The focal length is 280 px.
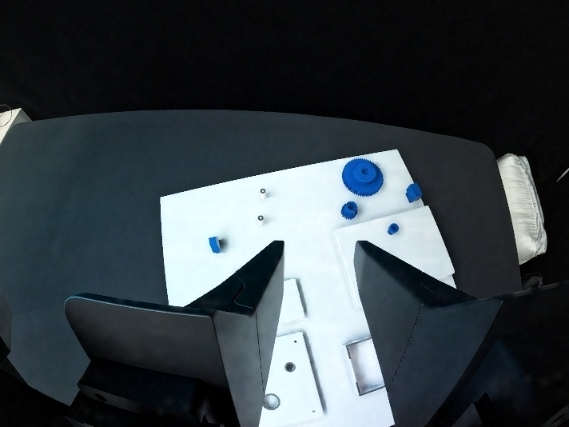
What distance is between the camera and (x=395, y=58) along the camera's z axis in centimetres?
72.6

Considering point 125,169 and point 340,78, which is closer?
point 125,169

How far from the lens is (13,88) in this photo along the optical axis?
2.623ft

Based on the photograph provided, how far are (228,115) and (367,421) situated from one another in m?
0.511

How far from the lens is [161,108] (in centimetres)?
102.6

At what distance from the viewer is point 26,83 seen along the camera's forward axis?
0.797m

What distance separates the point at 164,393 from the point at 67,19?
1.070 metres

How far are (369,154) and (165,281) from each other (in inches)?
14.08

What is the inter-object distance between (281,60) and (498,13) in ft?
2.198

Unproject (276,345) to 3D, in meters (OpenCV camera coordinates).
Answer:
(-0.010, 0.154, 0.306)

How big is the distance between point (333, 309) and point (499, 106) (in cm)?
103.2

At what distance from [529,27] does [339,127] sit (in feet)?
2.326

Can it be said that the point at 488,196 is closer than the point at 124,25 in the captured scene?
Yes

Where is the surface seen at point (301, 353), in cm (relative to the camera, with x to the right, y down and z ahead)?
(2.0, 16.4, 30.2)

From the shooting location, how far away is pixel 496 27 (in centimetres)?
50.5

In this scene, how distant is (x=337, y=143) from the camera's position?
44.3cm

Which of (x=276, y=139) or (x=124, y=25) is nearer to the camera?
(x=276, y=139)

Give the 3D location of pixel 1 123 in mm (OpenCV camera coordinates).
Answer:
(-1386, -428, 832)

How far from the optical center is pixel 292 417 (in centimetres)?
26.9

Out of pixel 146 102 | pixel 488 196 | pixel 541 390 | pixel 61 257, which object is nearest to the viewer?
pixel 541 390

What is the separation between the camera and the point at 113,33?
66.0 cm

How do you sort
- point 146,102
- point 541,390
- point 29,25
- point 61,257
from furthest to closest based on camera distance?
point 146,102, point 29,25, point 61,257, point 541,390

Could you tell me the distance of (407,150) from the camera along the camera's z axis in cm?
43.9
